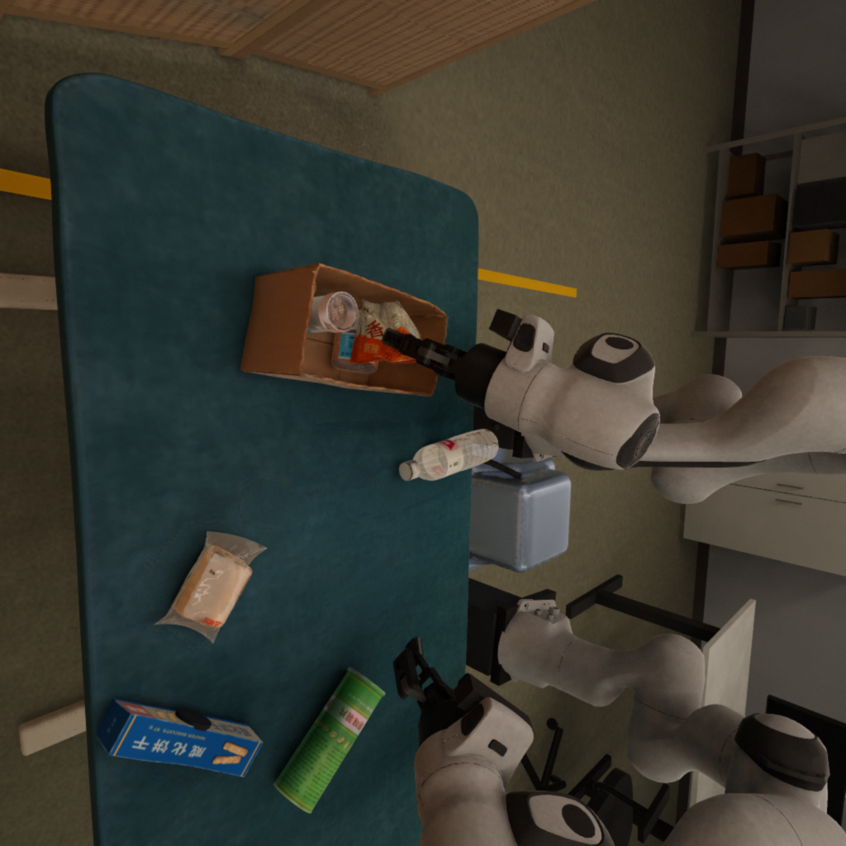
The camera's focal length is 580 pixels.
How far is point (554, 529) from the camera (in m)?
1.339
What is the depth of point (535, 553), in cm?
129.1
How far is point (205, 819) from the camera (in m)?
0.801
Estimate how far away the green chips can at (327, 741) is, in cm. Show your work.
True span ~ 6.8 cm
Edges: (309, 729), (346, 754)
Span in the image = sqrt((346 - 309)**2 + (754 - 729)**2) = 45 px
Distance from the camera = focal length * true span / span in the image = 580 * 6.8 / 45 = 87.6 cm
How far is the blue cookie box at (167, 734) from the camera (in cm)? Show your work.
True span ~ 21.2 cm
Edges: (100, 724), (259, 749)
Span in the image = sqrt((259 - 100)**2 + (749 - 724)**2) = 161 px
Distance from the camera = focal length * true span / span in the image = 580 * 21.2 / 161 = 76.4 cm
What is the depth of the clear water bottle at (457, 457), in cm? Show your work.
True span ~ 6.2 cm
Edges: (451, 437), (462, 470)
Span in the image = sqrt((462 - 451)**2 + (470 - 437)**2) = 35 px
Distance from the camera = focal length * true span / span in the image = 580 * 6.2 / 35 = 102.7 cm
